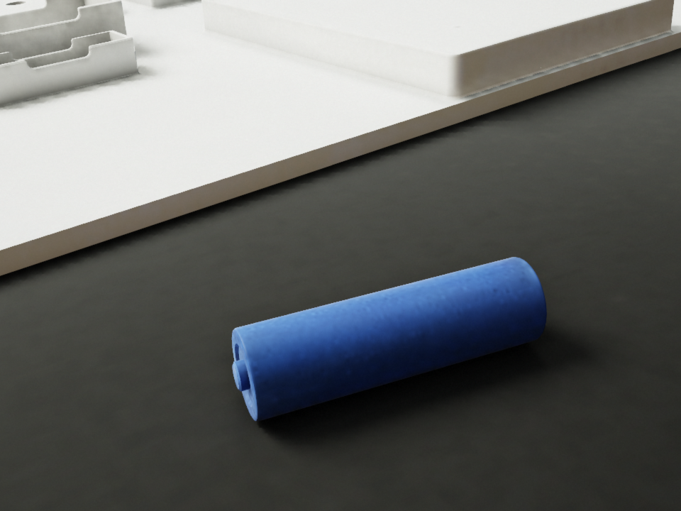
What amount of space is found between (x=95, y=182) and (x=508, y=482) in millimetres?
136

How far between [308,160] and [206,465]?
0.11 metres

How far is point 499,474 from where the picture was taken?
12.0cm

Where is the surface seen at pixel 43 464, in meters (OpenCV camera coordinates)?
(-0.044, 0.031, 0.129)

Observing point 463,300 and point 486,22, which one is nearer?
point 463,300

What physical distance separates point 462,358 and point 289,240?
6.5cm

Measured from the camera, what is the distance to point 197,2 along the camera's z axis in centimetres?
42.1

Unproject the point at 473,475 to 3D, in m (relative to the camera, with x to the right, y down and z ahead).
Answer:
(0.019, 0.031, 0.120)

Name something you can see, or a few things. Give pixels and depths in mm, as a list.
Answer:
- blue cylinder (301, 371): 127 mm

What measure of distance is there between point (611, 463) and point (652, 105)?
0.16 meters

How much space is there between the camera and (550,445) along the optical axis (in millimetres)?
124

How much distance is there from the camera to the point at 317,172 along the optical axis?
22.7cm

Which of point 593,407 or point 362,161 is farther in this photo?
point 362,161

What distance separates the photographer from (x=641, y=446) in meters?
0.12

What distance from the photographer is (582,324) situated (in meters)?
0.15

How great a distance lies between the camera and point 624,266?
16.9 cm

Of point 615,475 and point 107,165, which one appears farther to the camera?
point 107,165

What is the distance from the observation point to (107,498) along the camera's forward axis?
0.399ft
